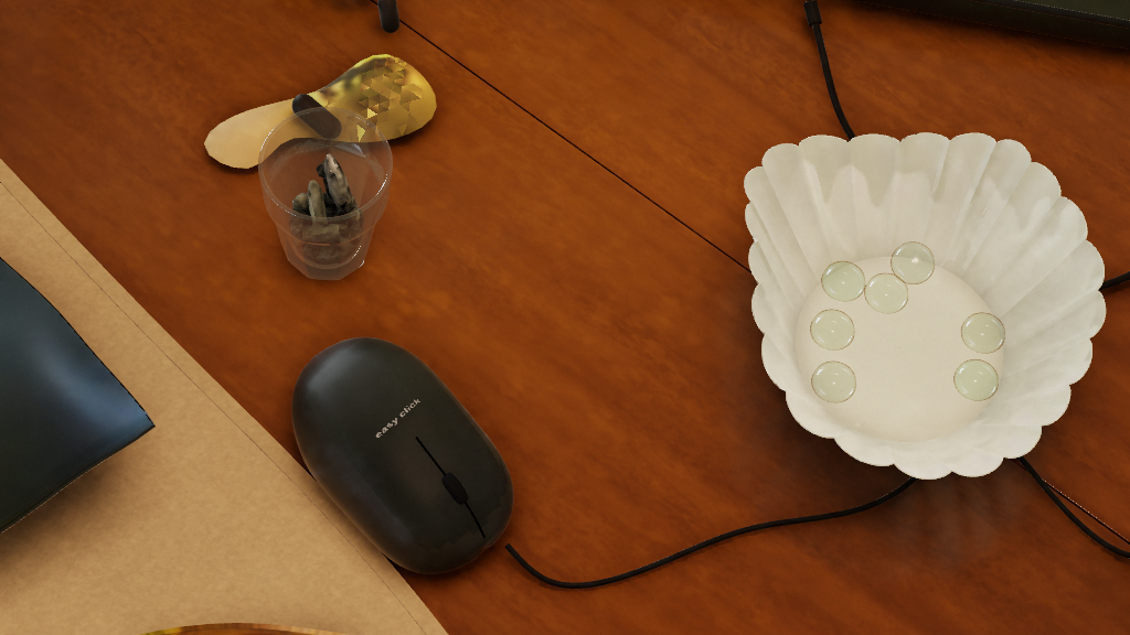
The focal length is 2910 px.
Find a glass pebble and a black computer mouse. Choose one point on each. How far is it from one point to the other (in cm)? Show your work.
Glass pebble: pixel (829, 335), depth ≈ 116.1 cm
Black computer mouse: pixel (419, 432), depth ≈ 110.5 cm
Gap in the image plane ≈ 16.4 cm
Depth gap = 116.1 − 110.5 = 5.6 cm
Distance = √(gap in the image plane² + depth gap²) = √(16.4² + 5.6²) = 17.3 cm
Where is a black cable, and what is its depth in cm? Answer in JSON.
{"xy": [862, 508], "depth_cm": 113.5}
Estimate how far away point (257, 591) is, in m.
1.107
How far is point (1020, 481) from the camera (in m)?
1.148
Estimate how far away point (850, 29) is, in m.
1.245
